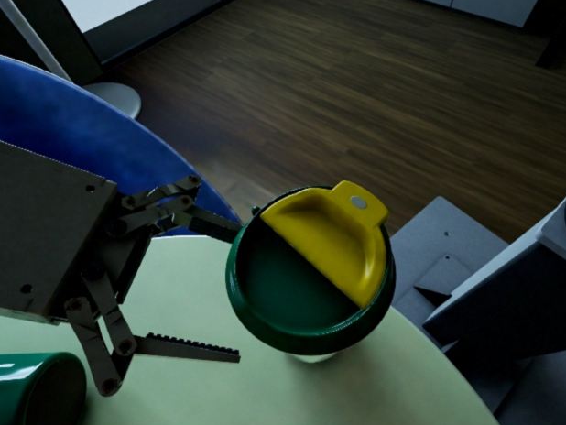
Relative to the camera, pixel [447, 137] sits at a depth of 1.3 metres.
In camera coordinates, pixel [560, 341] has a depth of 0.3 metres.
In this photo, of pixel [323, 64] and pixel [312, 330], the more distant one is pixel [323, 64].
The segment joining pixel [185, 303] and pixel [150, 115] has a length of 1.5 metres.
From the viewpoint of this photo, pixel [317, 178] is 1.2 metres away.
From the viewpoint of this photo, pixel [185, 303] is 0.3 metres away.
